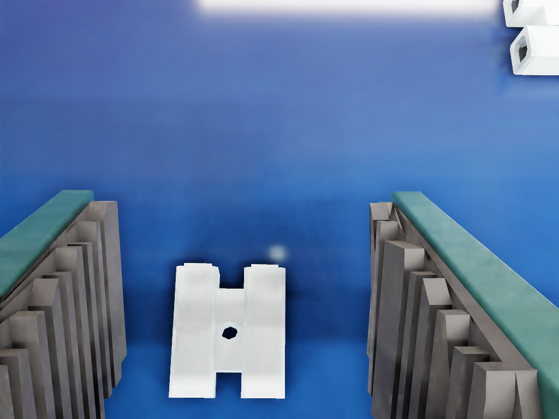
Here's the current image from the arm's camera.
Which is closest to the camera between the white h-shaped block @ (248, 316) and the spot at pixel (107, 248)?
The spot at pixel (107, 248).
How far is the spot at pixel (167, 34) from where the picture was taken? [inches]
Around 4.6 in.
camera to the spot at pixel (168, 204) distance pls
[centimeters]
Around 10.7 cm.
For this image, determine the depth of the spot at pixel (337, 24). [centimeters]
Around 12.0 cm.
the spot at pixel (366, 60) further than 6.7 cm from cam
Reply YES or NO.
YES.
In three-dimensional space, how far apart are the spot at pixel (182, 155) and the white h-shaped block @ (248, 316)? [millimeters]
Around 33 mm.
